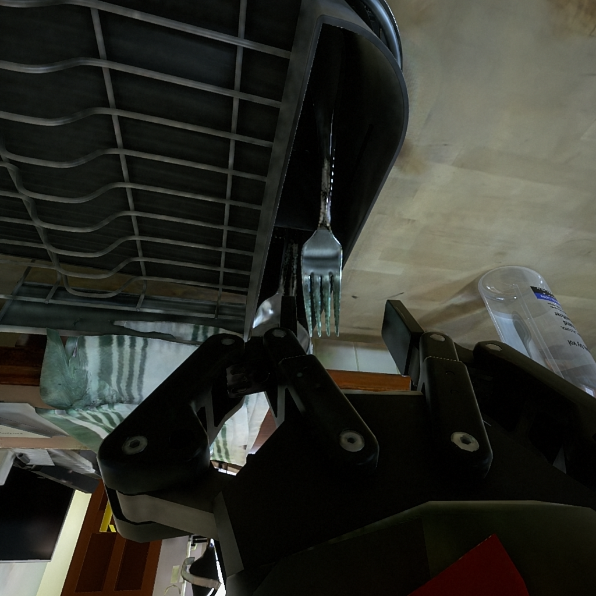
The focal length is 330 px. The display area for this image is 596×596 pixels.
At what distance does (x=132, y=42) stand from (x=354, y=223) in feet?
0.614

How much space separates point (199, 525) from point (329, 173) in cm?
17.9

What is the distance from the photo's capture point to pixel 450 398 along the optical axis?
0.089m

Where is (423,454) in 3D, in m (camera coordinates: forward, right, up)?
(0.079, 0.030, -0.037)

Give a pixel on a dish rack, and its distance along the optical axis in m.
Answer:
(35,304), 0.355 m

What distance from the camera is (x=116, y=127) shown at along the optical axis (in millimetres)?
250

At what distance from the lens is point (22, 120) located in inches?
8.29

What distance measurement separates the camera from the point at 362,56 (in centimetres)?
18.8

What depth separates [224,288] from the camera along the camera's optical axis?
0.395m

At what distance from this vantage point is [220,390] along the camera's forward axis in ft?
0.394

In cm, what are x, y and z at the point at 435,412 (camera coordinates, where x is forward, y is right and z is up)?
(8.4, 3.4, -2.9)

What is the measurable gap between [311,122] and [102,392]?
13.37 inches

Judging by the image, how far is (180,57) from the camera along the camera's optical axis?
22.4cm

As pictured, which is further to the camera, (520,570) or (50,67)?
(50,67)

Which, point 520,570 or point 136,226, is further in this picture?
point 136,226

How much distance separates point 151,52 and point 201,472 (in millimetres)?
261

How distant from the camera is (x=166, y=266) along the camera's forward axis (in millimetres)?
385

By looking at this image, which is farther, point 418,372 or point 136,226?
point 136,226
